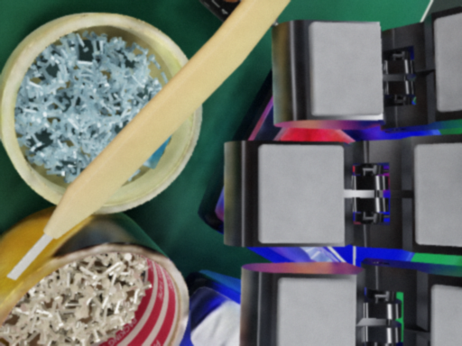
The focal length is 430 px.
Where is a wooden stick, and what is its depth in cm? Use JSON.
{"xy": [152, 120], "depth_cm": 12.2}
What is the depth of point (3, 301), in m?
0.148
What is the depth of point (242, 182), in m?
0.114
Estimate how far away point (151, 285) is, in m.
0.218
